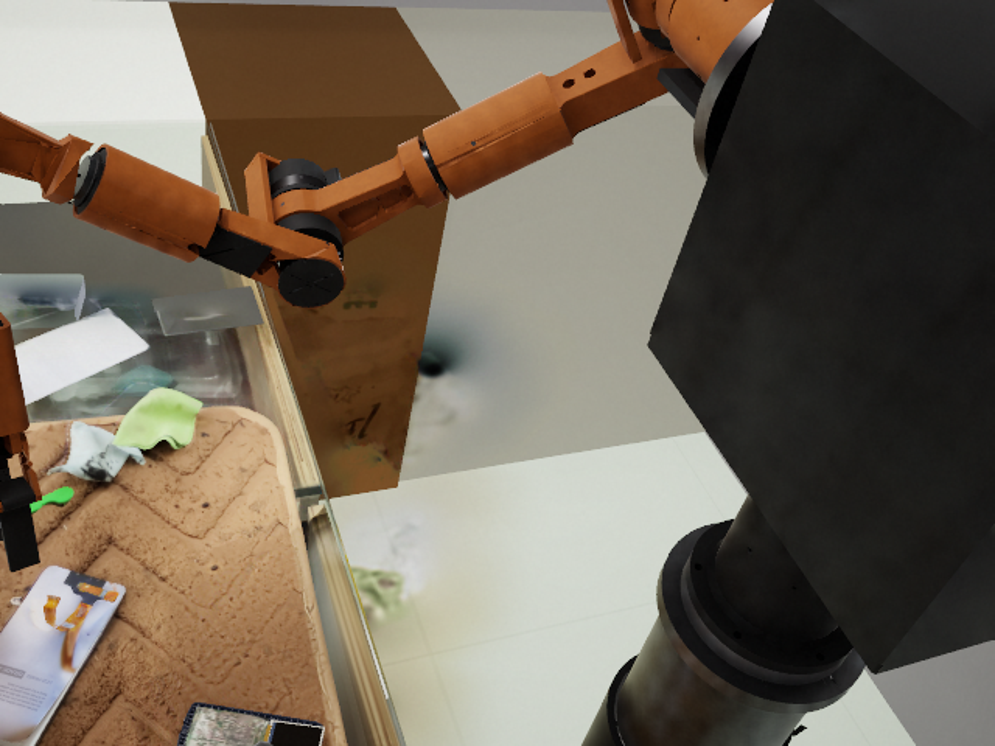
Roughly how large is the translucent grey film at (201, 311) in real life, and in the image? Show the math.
Real span ≈ 11.8 cm
Opposite edges: (157, 318), (257, 304)
Span in pixels = √((257 - 157)² + (318 - 304)²) = 101 px
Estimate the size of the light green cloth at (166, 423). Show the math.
Real span ≈ 6.9 cm
Opposite edges: (127, 412), (194, 431)
Span in pixels = √((194 - 127)² + (431 - 412)²) = 70 px
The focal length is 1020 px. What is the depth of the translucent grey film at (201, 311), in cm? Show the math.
Depth = focal length × real span / span in pixels = 1020 × 11.8 / 101 = 119.2 cm
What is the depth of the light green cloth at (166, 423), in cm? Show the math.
Depth = focal length × real span / span in pixels = 1020 × 6.9 / 70 = 100.5 cm
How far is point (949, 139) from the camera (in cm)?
46.5
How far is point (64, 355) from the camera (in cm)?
111.8
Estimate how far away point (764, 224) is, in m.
0.593
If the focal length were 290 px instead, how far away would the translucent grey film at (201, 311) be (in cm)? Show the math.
Depth = focal length × real span / span in pixels = 290 × 11.8 / 101 = 33.9 cm
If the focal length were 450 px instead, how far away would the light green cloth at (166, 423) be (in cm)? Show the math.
Depth = focal length × real span / span in pixels = 450 × 6.9 / 70 = 44.4 cm
